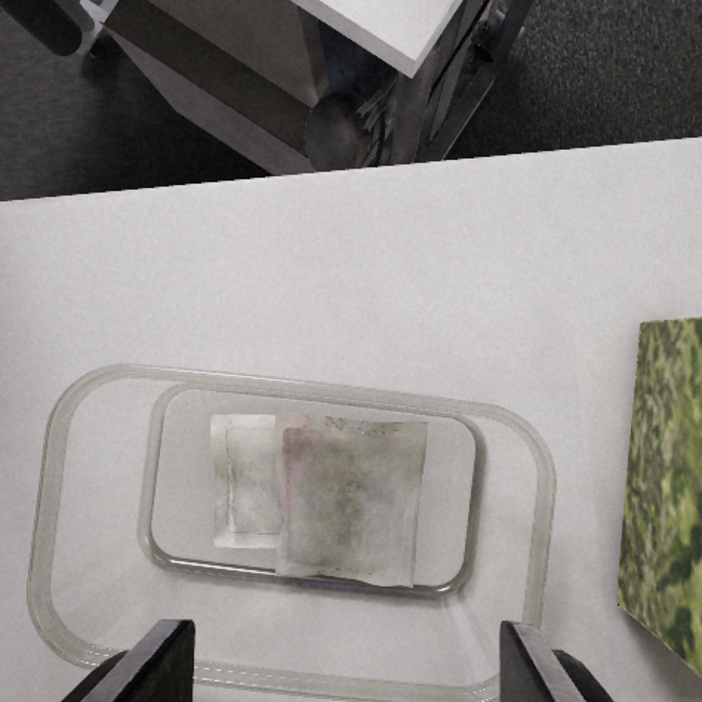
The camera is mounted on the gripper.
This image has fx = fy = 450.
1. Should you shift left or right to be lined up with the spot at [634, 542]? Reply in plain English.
Easy: right.
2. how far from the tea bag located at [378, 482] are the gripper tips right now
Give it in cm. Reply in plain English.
Approximately 9.0cm.
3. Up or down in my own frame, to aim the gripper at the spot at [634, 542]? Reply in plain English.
It's down.
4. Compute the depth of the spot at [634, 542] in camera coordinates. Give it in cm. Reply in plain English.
About 20.0cm.
